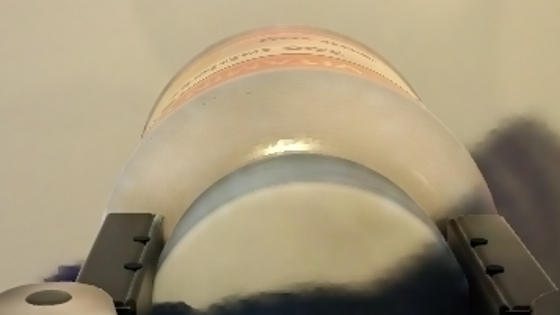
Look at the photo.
In the actual world, the point at column 278, row 271 is how far from the point at column 424, row 91?

153 mm.

How far are the point at column 430, row 268 and the point at column 438, row 243 from each other?

3 mm.

How much distance separates the camera from the point at column 438, row 243?

137 mm.

Which is farther from the spot the photo was taken from, the point at column 171, row 187 or the point at column 541, row 146?

The point at column 541, row 146.

Find the depth of the point at column 430, row 268.

138 mm.

what is distance of the point at column 424, row 91 to the camera

284 mm.

The point at column 327, row 55 vs the point at column 278, row 271: is the first one nearer the camera?

No.

